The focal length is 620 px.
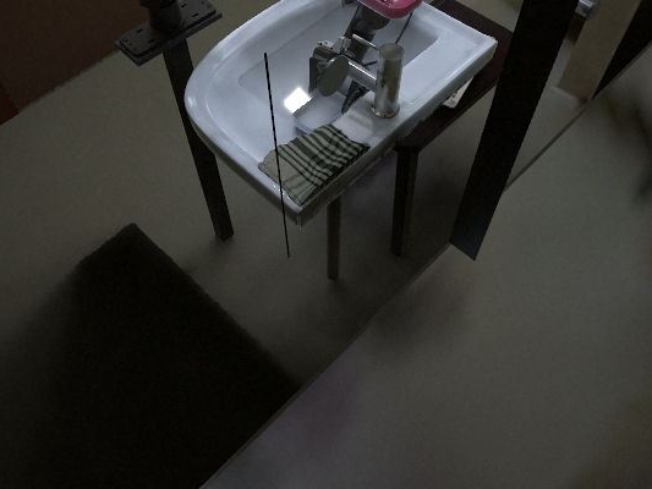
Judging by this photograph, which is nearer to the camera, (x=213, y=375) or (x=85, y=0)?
(x=213, y=375)

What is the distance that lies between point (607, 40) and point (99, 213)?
1.720 meters

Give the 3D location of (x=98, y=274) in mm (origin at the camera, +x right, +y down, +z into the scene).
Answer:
(-688, 91, 1852)

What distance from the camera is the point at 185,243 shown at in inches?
75.05

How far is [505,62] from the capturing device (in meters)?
1.291

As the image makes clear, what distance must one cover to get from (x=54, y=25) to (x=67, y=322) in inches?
41.13

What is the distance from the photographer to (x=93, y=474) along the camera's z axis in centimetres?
155.0

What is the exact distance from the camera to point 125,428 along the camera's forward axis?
5.284 ft

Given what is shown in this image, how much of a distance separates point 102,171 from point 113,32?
59.9 centimetres

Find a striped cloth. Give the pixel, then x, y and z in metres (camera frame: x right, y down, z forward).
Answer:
(317, 152), at (-0.015, -0.161, 1.072)

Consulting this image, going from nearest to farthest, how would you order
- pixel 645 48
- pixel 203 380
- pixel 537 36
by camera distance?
pixel 537 36, pixel 203 380, pixel 645 48

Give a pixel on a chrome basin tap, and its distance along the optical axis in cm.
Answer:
[387,87], 105.1 cm

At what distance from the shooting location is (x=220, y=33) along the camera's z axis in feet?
7.905

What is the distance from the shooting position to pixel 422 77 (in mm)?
1175

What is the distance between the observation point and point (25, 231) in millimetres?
1934

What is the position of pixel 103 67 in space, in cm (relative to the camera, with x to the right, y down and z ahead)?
(-84.1, -66.8, 231.6)

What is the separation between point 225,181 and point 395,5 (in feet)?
3.974

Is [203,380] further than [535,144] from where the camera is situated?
No

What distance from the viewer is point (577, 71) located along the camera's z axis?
7.029 feet
